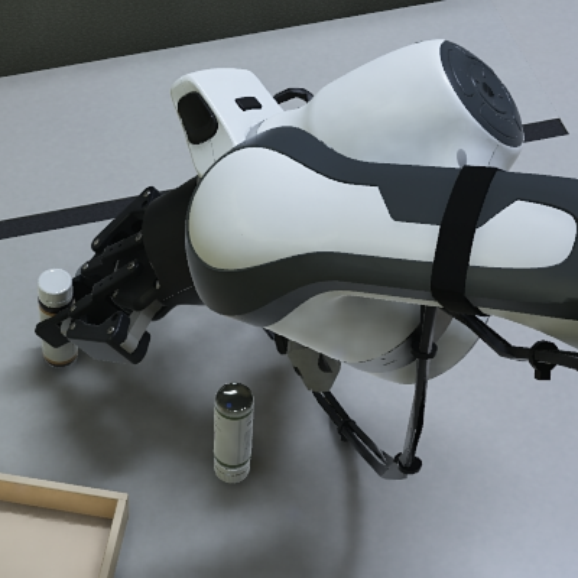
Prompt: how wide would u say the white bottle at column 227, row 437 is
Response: 2.4 cm

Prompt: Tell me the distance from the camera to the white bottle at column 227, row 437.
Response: 100.6 cm

